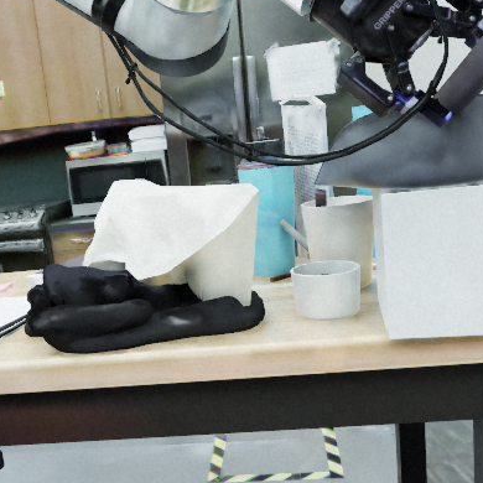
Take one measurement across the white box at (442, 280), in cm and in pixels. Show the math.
Actual size ≈ 15.4 cm
Edge pixels: (438, 187), (445, 336)
Size in the image = √((445 − 438)² + (336 − 187)²) = 149 px
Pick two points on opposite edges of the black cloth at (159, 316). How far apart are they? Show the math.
Actual size ≈ 26.6 cm
Edge pixels: (31, 306), (258, 324)
Size in the image = √((258 − 31)² + (324 − 306)²) = 228 px
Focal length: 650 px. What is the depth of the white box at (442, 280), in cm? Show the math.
Depth = focal length × actual size ÷ size in the image = 650 × 15.4 ÷ 149 = 67.2 cm
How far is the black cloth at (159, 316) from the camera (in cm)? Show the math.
Depth = focal length × actual size ÷ size in the image = 650 × 26.6 ÷ 228 = 75.8 cm
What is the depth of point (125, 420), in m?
0.78
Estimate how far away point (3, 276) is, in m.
1.32
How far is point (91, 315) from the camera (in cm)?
73.9
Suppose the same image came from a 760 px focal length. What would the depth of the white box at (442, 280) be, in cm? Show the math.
Depth = focal length × actual size ÷ size in the image = 760 × 15.4 ÷ 149 = 78.6 cm
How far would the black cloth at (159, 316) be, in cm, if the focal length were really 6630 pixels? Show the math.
Depth = focal length × actual size ÷ size in the image = 6630 × 26.6 ÷ 228 = 773.5 cm
